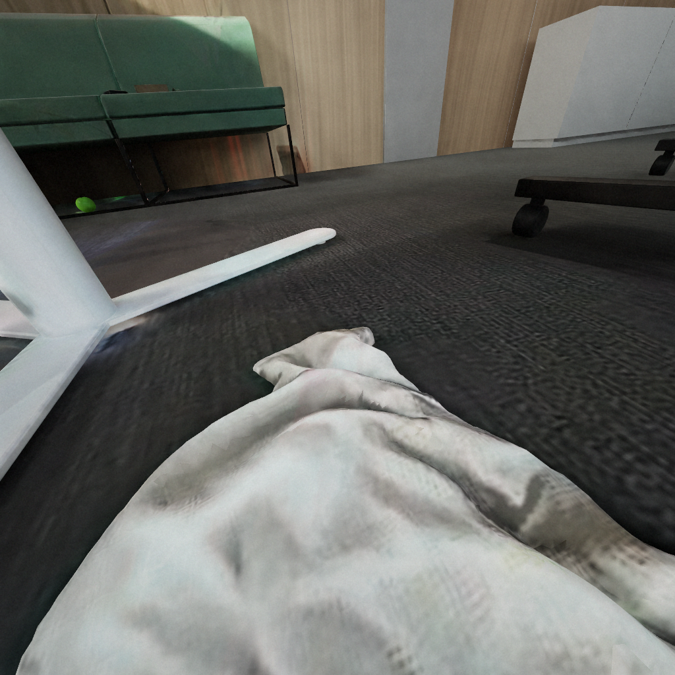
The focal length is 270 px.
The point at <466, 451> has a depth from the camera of 178 mm.
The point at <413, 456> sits 183 mm from the camera.
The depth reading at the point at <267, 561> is 140 mm.
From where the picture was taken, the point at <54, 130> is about 1105 mm away.
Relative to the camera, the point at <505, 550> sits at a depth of 124 mm.
